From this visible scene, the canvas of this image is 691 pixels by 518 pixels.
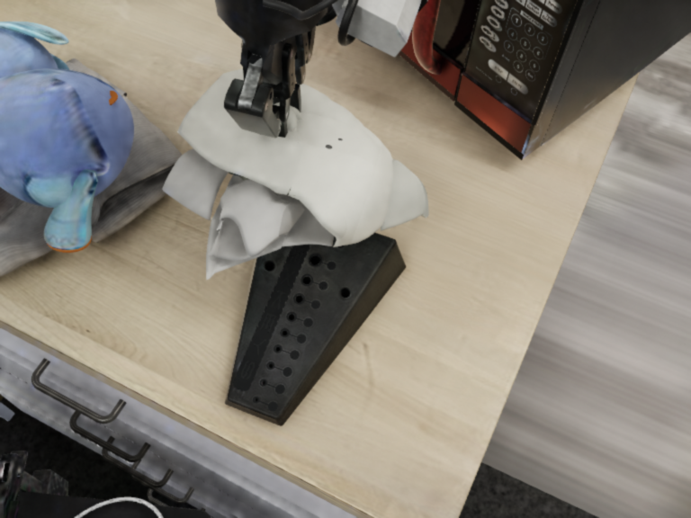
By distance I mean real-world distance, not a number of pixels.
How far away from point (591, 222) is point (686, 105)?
49.3cm

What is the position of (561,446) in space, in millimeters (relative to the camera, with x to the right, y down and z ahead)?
(449, 389, 1495)

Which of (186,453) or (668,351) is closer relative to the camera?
(186,453)

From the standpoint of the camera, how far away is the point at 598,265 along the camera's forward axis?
170.7 cm

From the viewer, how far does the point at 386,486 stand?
2.017ft

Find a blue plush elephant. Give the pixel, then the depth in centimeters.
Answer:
(79, 126), 63.7 centimeters

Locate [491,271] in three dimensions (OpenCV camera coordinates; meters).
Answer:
(0.146, 0.012, 0.717)

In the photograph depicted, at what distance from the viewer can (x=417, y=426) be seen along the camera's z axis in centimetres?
64.0

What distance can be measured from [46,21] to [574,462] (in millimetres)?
1248

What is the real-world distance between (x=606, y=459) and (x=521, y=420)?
185mm

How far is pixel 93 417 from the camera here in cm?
76.2

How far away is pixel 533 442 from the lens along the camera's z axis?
1499 mm

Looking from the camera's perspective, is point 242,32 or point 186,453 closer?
point 242,32

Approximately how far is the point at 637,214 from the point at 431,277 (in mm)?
1247

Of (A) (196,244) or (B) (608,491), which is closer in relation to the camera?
(A) (196,244)

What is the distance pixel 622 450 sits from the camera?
149.1 cm

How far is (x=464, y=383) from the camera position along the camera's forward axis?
660 mm

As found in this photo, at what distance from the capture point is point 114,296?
2.294 ft
